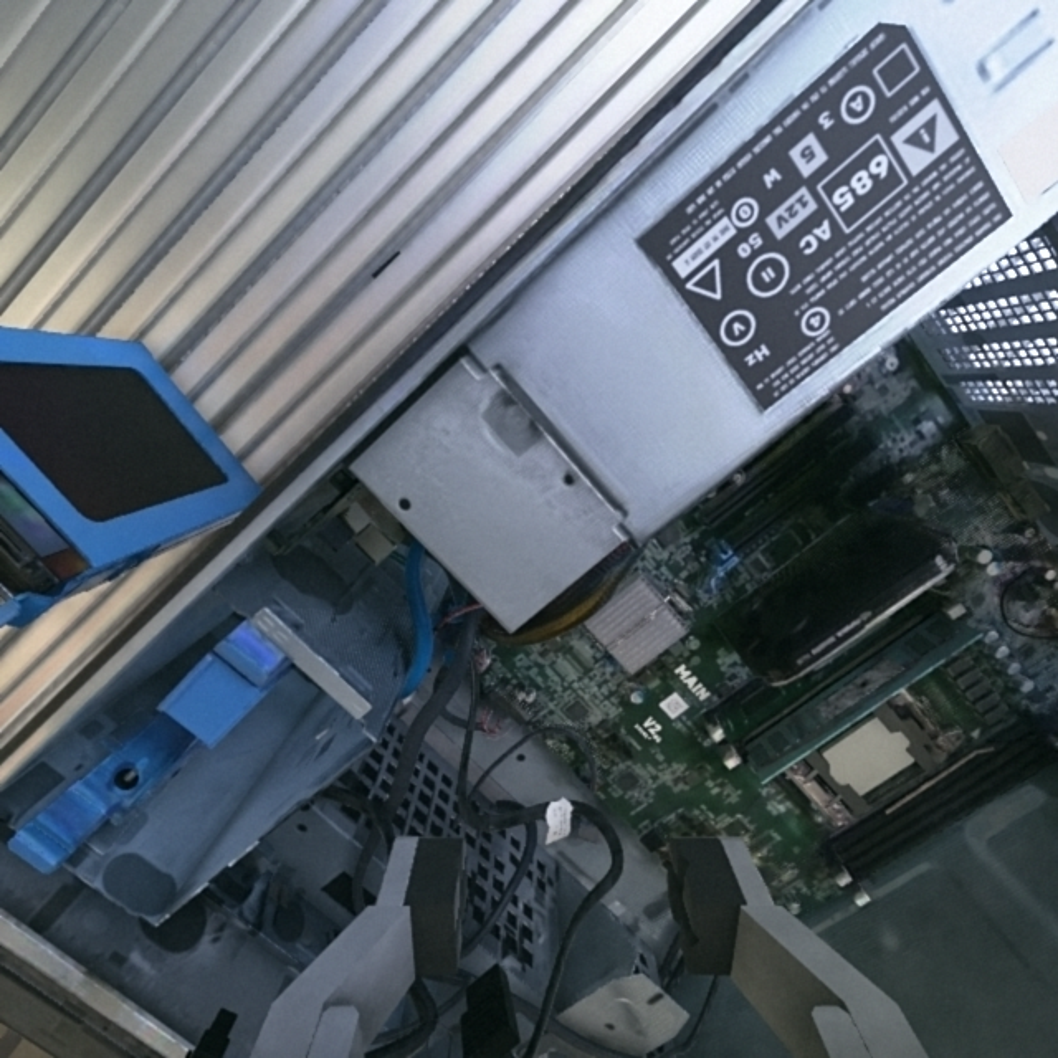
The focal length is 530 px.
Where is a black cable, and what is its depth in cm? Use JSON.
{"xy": [483, 824], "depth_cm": 20.8}
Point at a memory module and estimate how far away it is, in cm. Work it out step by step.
Position in the image: (774, 757)
Opposite edges: (751, 765), (962, 622)
Span in the image = √((962 − 751)² + (765 − 622)²) = 255 px
Real span ≈ 13.3 cm
Depth = focal length × real span ÷ span in the image = 530 × 13.3 ÷ 255 = 27.6 cm
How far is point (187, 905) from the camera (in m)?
0.218
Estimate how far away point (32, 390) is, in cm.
21.2
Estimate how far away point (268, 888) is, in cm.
24.2
